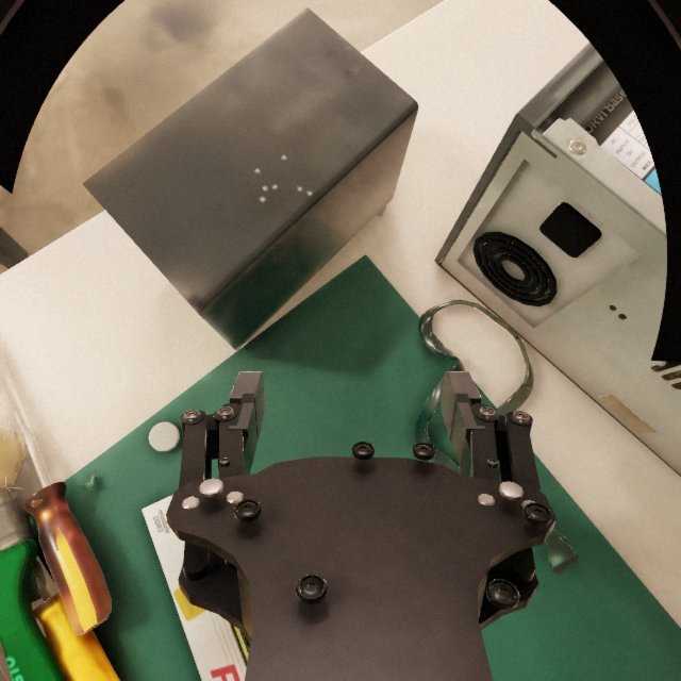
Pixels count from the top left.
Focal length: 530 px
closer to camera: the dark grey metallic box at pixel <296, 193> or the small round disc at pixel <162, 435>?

the dark grey metallic box

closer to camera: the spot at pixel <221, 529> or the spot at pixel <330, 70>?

the spot at pixel <221, 529>

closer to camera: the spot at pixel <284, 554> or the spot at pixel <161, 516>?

the spot at pixel <284, 554>

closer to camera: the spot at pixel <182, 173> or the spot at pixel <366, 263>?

the spot at pixel <182, 173>

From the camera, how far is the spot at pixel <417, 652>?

0.094 m

